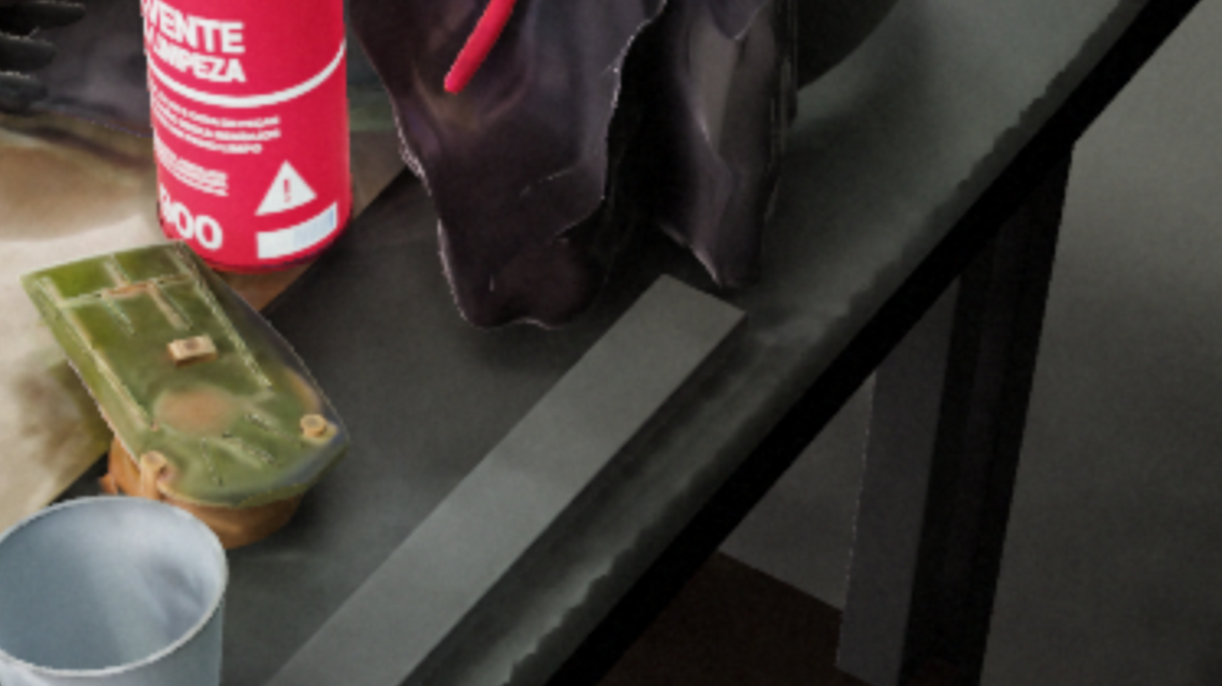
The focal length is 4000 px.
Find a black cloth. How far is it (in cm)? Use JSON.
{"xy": [534, 132], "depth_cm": 168.0}
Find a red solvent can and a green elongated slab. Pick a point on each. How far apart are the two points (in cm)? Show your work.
Red solvent can: at (249, 17), depth ≈ 163.0 cm
Green elongated slab: at (191, 380), depth ≈ 163.0 cm
Offset across the image ≈ 15.0 cm
Depth offset = 163.0 - 163.0 = 0.0 cm
Total distance = sqrt(offset across the image^2 + depth offset^2) = sqrt(15.0^2 + 0.0^2) = 15.0 cm
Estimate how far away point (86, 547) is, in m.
1.510
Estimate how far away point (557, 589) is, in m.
1.613
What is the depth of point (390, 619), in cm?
157.9
